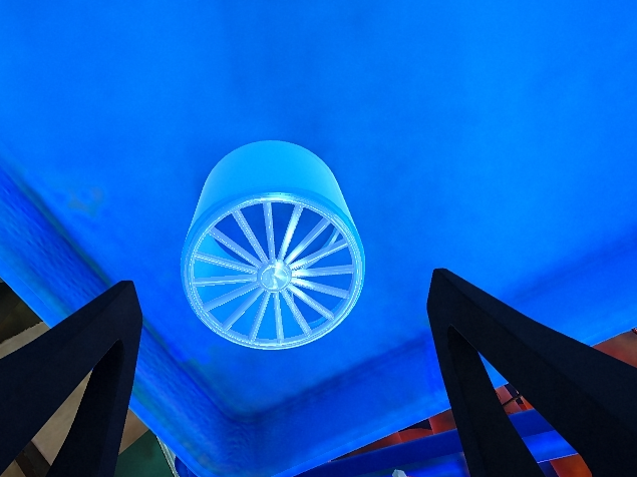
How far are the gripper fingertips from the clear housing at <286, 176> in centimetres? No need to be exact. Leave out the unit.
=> 3
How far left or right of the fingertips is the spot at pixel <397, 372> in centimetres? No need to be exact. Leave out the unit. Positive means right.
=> 5
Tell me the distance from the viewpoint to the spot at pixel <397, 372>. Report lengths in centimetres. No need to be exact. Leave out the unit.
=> 20
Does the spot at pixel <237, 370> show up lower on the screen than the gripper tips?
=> yes
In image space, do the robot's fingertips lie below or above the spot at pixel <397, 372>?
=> above
